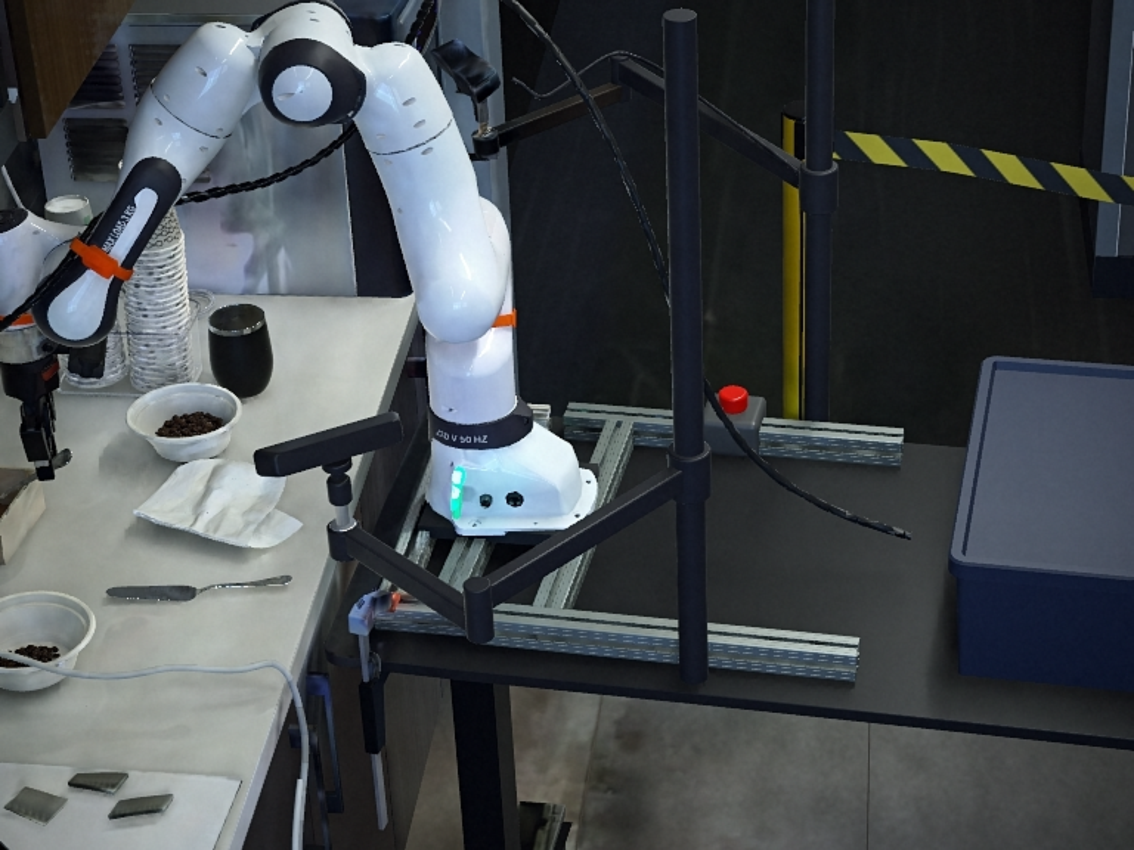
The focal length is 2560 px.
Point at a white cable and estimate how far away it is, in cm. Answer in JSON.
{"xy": [43, 667], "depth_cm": 293.5}
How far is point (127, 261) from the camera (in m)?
3.008
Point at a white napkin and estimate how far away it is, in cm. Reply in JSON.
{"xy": [254, 521], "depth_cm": 325.2}
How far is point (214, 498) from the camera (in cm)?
329.4
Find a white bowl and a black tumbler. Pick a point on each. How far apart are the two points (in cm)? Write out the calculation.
White bowl: pixel (183, 396), depth ≈ 349.7 cm
Black tumbler: pixel (250, 344), depth ≈ 351.3 cm
Gap in the image plane ≈ 11.4 cm
Depth gap = 351.3 - 349.7 = 1.6 cm
Straight-line distance = sqrt(gap in the image plane^2 + depth gap^2) = sqrt(11.4^2 + 1.6^2) = 11.5 cm
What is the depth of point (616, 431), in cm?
348.1
